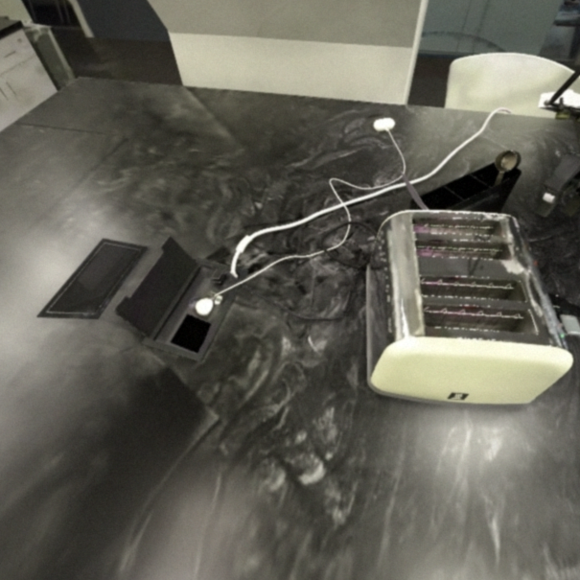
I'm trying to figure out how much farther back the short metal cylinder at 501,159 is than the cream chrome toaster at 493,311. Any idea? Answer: 279 mm
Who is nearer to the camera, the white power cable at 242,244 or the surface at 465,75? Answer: the white power cable at 242,244
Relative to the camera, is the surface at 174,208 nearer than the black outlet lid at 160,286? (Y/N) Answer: N
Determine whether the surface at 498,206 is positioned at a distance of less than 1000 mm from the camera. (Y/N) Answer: Y
